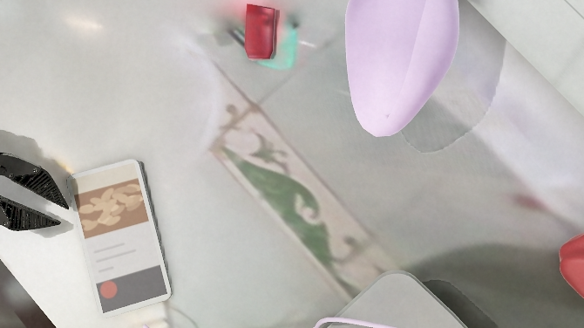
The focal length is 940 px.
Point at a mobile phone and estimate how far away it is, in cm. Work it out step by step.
Location: (106, 215)
Edge pixels: (101, 165), (137, 308)
Apparent size = √((137 - 101)² + (308 - 165)²) = 147 px
Real size ≈ 16.3 cm
Depth = focal length · real size / apparent size = 940 · 16.3 / 147 = 104.2 cm
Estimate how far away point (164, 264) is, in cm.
102.8
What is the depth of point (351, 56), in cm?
95.5
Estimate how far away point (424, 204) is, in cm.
103.4
